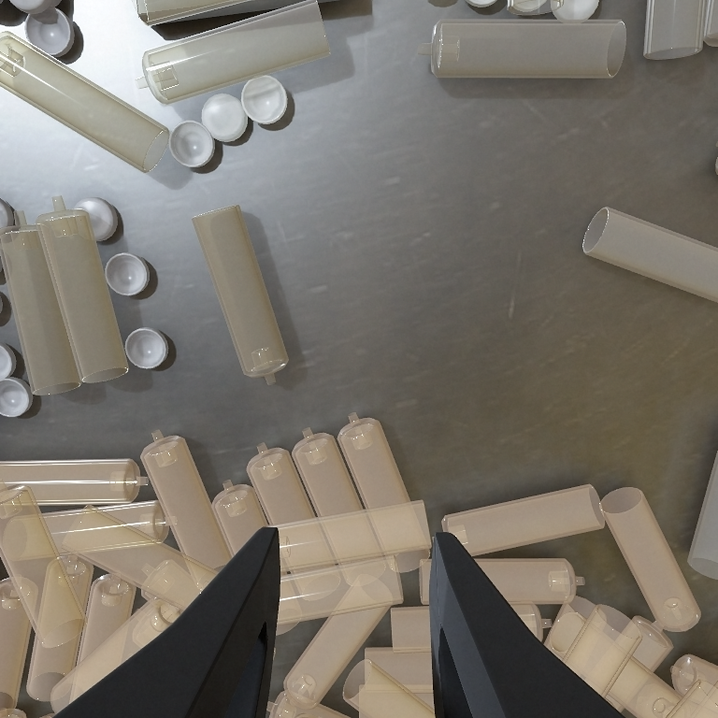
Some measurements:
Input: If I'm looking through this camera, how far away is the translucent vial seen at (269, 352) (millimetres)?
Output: about 188 millimetres
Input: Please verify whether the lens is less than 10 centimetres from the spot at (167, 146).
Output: no
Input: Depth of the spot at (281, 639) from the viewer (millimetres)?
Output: about 227 millimetres
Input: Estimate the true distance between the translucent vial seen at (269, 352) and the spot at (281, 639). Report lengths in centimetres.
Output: about 11 centimetres
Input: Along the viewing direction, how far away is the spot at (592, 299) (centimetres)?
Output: about 20 centimetres
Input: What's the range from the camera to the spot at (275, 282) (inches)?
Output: about 8 inches
